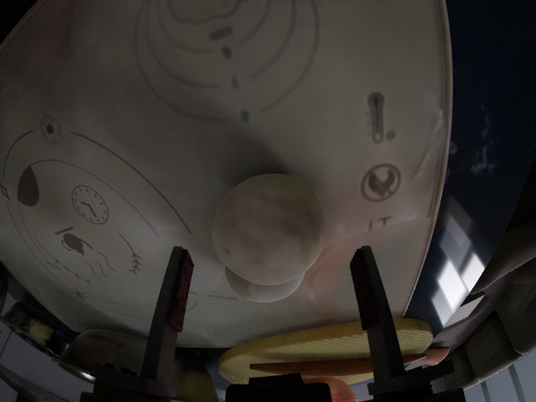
How far is it from the fingertips to the point at (x=319, y=54), in centimetres? Roughly is fine. -> 11 cm from the fingertips.
You're trying to reach the point at (x=81, y=100). Move left or right? -> Easy: left.
How long is a straight line from the fingertips to the point at (x=204, y=301), in centimetres? Roughly is fine. -> approx 15 cm
Tell me the along-axis distance from the gripper's tips to the point at (x=81, y=100). (in centimetres) Roughly is fine. -> It's 6 cm.
